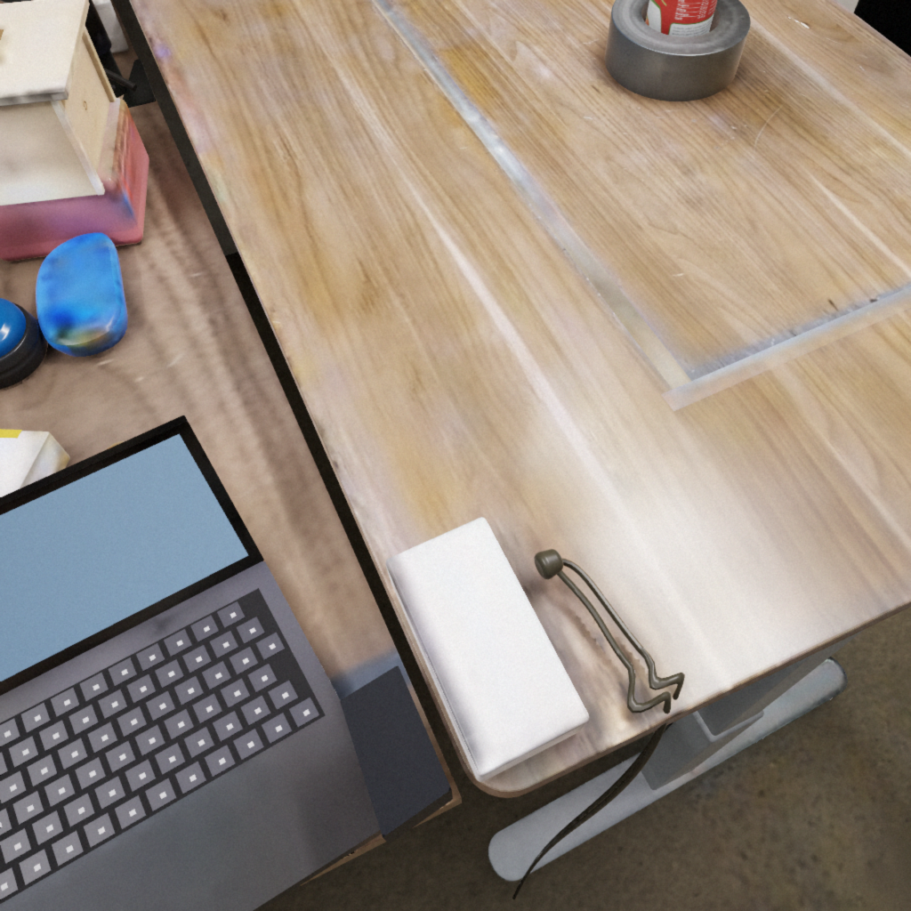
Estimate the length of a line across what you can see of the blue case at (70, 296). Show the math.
True span ≈ 8.0 cm
Edges: (36, 302), (123, 289)
Span in the image = sqrt((123 - 36)^2 + (302 - 289)^2) = 88 px
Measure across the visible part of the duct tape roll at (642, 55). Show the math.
True span ≈ 13.7 cm
Edges: (604, 50), (742, 50)
Span in the image = 742 - 604 = 138 px
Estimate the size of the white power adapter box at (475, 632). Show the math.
True span ≈ 14.2 cm
Edges: (429, 540), (536, 754)
Span in the image = sqrt((536 - 429)^2 + (754 - 540)^2) = 239 px
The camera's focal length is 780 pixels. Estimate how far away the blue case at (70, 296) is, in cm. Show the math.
Depth = focal length * true span / span in the image = 780 * 8.0 / 88 = 70.9 cm
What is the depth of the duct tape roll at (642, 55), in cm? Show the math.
Depth = focal length * true span / span in the image = 780 * 13.7 / 138 = 77.4 cm
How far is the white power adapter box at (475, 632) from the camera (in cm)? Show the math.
Depth = focal length * true span / span in the image = 780 * 14.2 / 239 = 46.3 cm
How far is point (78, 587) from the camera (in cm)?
54.4
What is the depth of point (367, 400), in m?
0.610
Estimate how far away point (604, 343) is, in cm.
63.6
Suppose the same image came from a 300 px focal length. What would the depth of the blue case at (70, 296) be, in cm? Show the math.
Depth = focal length * true span / span in the image = 300 * 8.0 / 88 = 27.3 cm
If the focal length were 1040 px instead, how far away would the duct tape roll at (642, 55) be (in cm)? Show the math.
Depth = focal length * true span / span in the image = 1040 * 13.7 / 138 = 103.2 cm
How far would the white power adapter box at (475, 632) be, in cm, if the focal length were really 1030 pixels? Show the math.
Depth = focal length * true span / span in the image = 1030 * 14.2 / 239 = 61.2 cm
